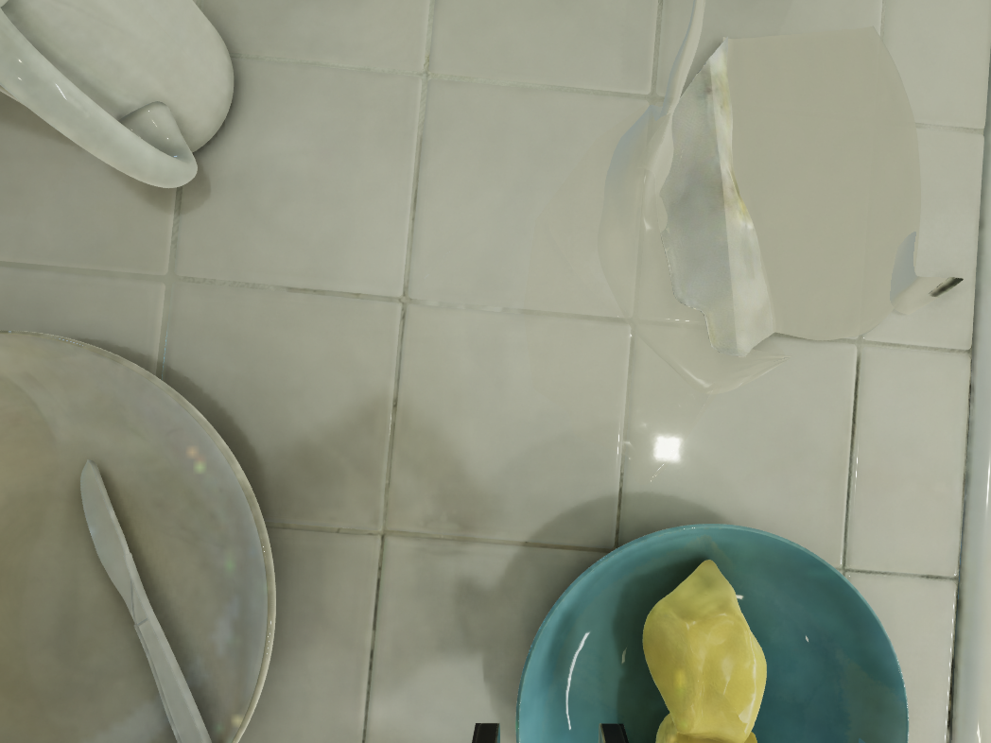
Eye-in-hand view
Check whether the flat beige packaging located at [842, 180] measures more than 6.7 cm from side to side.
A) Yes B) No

A

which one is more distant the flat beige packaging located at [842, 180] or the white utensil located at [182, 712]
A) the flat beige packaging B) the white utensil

A

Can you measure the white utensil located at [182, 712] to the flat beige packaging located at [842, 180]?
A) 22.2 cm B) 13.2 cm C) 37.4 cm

C

